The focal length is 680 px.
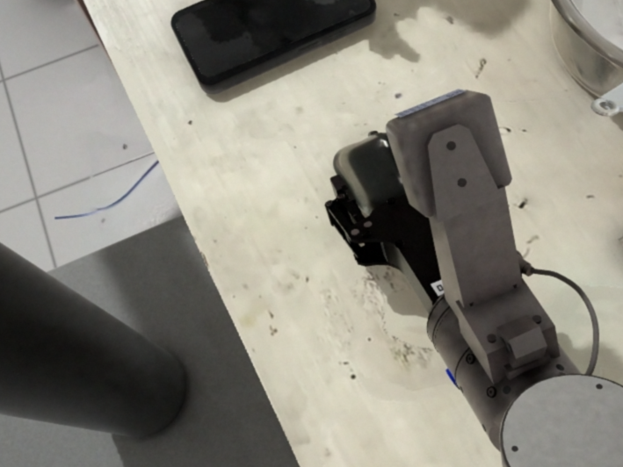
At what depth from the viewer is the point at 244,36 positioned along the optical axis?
571mm

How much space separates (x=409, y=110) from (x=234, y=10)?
0.310m

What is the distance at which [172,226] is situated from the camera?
106.9 centimetres

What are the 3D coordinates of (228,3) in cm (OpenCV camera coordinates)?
(-7.1, -19.7, 58.3)

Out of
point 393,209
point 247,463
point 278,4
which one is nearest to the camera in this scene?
point 393,209

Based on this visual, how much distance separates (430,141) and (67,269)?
874 mm

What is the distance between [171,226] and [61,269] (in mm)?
181

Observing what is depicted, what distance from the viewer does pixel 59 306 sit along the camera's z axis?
1.859 ft

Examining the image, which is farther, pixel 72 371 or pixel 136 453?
pixel 136 453

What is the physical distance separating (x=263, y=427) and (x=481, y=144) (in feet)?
2.405

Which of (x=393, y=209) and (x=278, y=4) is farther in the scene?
(x=278, y=4)

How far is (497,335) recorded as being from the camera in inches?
13.10

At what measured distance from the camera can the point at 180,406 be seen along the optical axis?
965 millimetres

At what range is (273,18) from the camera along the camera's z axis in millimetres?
575

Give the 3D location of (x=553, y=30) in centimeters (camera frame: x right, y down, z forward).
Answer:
(19.5, -16.4, 55.4)

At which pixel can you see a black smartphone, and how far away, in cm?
[338,3], 57.6 cm

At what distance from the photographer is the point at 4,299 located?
1.551ft

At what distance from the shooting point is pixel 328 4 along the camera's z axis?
0.576 meters
